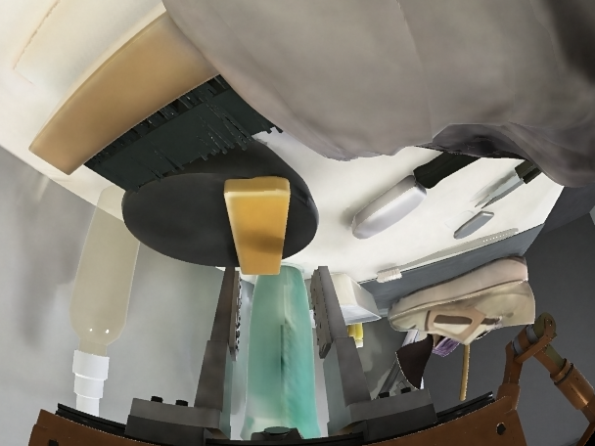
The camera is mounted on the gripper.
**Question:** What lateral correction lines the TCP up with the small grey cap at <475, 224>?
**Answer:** Right by 7.4 inches

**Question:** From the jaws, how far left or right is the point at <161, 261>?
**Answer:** Left by 3.8 inches

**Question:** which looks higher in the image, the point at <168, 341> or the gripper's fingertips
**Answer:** The gripper's fingertips

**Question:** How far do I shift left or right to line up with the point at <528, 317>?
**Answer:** Right by 14.5 inches

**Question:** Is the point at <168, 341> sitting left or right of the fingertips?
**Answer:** Left

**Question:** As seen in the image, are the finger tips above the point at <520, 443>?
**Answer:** Yes

